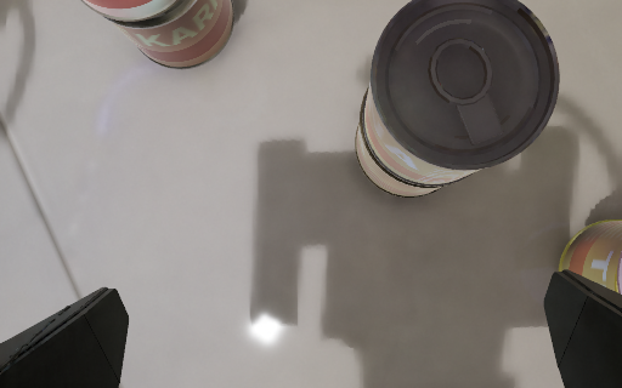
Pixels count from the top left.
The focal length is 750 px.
3D distance between the small can at pixel (372,171) and the spot at pixel (549,300): 7.4 in
3D distance between the spot at pixel (479,143) and the spot at pixel (417,16): 1.6 in
3D distance between the spot at pixel (377,64) and the spot at pixel (471,46): 1.1 in
